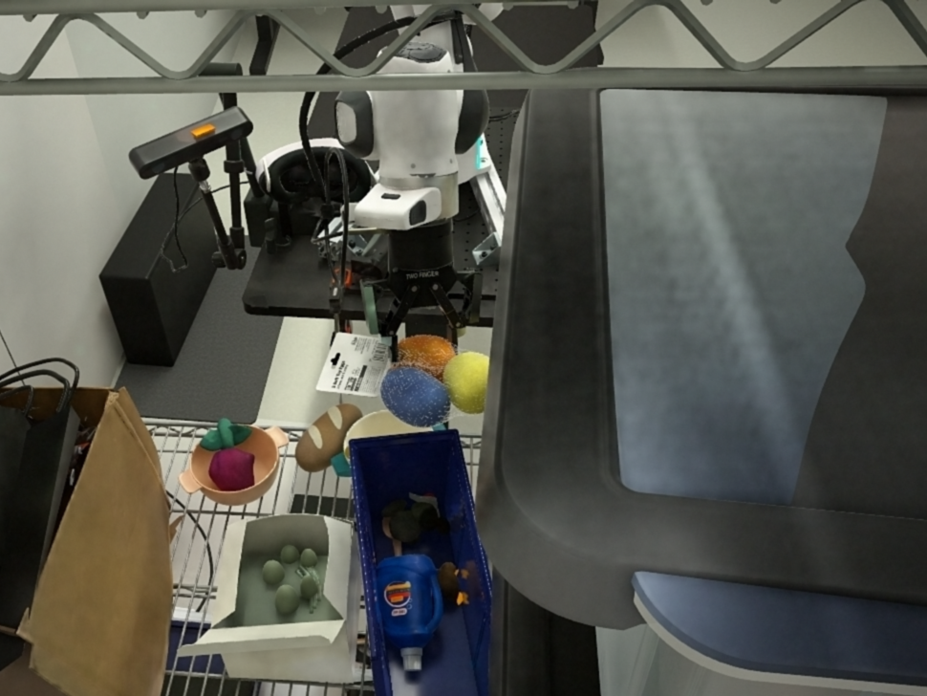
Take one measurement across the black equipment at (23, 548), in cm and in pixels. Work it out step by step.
Actual span ≈ 21.9 cm
Opposite edges: (4, 627), (56, 413)
Span in the image = sqrt((56 - 4)^2 + (627 - 413)^2) = 220 px
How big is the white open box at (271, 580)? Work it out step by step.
Actual span ≈ 18.4 cm
Opposite edges: (264, 678), (277, 514)
Span in the image = sqrt((277 - 264)^2 + (678 - 514)^2) = 165 px
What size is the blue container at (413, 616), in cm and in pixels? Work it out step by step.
Actual span ≈ 12.6 cm
Opposite edges: (404, 555), (420, 670)
Span in the image = sqrt((420 - 404)^2 + (670 - 555)^2) = 116 px
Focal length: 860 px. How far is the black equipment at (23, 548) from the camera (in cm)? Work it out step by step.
Depth = focal length * actual span / span in the image = 860 * 21.9 / 220 = 85.6 cm
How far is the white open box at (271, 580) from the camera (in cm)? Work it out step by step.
Depth = focal length * actual span / span in the image = 860 * 18.4 / 165 = 95.9 cm
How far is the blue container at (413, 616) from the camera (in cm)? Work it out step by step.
Depth = focal length * actual span / span in the image = 860 * 12.6 / 116 = 93.4 cm
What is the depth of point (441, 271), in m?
0.989
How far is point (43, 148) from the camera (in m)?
1.973
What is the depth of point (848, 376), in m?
0.465
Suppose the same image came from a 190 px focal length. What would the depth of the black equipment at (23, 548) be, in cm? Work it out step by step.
Depth = focal length * actual span / span in the image = 190 * 21.9 / 220 = 18.9 cm
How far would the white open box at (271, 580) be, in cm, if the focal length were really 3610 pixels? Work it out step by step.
Depth = focal length * actual span / span in the image = 3610 * 18.4 / 165 = 402.6 cm
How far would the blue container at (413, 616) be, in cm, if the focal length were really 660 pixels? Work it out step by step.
Depth = focal length * actual span / span in the image = 660 * 12.6 / 116 = 71.7 cm
